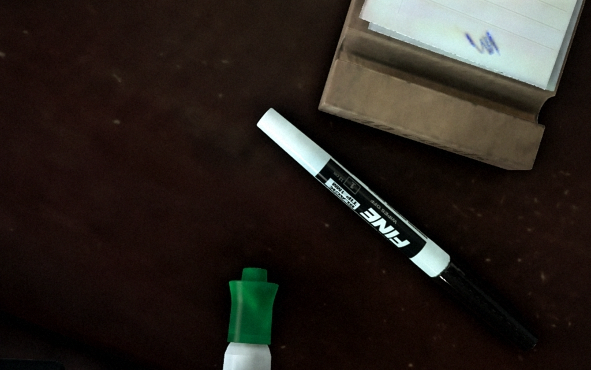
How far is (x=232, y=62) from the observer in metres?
0.199

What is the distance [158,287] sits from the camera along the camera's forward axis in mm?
200

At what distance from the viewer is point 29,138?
19.6 centimetres

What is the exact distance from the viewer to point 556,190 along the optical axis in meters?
0.209

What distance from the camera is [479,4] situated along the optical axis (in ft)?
0.593

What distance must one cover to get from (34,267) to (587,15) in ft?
0.780

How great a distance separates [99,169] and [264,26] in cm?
8.3

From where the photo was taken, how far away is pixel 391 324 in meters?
0.206

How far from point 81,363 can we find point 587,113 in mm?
217

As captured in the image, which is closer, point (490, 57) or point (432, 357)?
point (490, 57)

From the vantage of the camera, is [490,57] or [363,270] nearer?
[490,57]

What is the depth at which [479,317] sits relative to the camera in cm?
20.8

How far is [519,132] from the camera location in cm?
18.8

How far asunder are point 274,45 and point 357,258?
89mm

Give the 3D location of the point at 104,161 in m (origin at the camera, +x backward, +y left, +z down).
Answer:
(-0.198, 0.073, -0.009)

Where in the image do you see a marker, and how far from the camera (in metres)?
[421,256], 0.195 metres

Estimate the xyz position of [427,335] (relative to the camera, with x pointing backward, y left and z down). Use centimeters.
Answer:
(-20.7, -5.3, 6.0)
